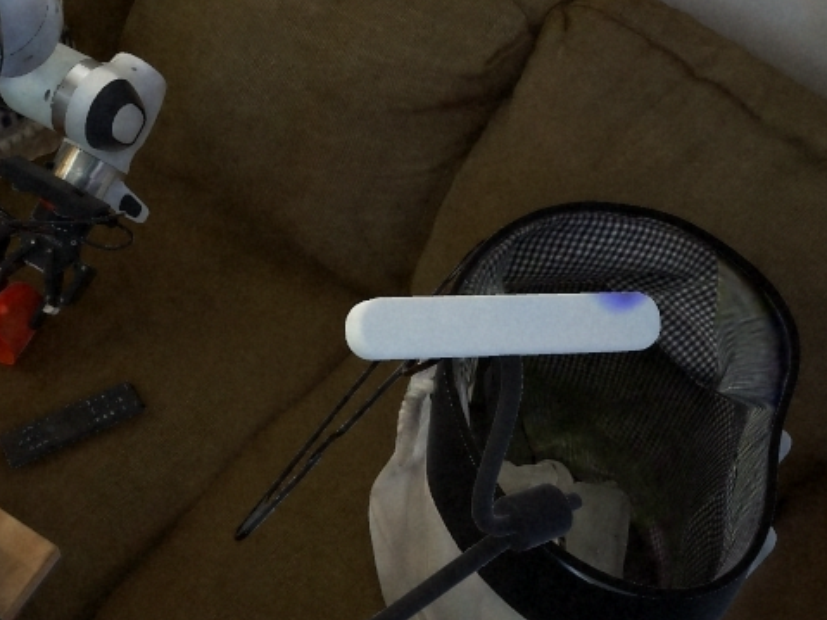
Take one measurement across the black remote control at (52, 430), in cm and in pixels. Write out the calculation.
Physical span: about 17.4 cm
Opposite edges: (5, 452), (138, 393)
Span in pixels = sqrt((138 - 5)^2 + (452 - 393)^2) = 145 px
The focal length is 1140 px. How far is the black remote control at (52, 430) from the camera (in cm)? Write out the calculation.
Depth = focal length * physical span / span in pixels = 1140 * 17.4 / 145 = 136.8 cm
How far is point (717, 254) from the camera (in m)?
1.07
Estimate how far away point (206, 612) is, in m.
1.27
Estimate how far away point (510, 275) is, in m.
1.04
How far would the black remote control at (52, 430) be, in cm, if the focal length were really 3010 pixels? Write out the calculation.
Depth = focal length * physical span / span in pixels = 3010 * 17.4 / 145 = 361.2 cm
